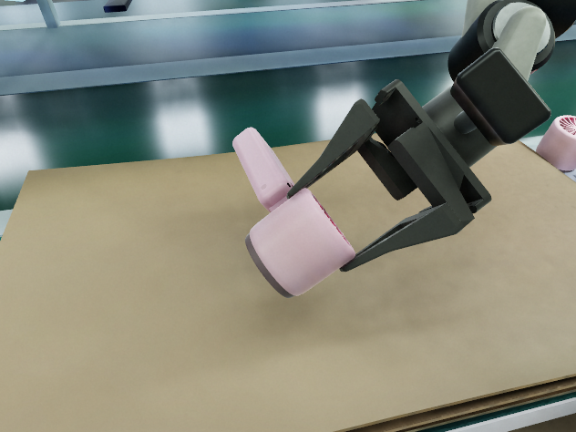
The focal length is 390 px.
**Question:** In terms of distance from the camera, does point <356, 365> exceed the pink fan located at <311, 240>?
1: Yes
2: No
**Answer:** 1

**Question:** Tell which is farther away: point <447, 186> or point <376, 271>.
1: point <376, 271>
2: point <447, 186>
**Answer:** 1

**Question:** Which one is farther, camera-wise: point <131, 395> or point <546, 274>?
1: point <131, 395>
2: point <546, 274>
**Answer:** 2

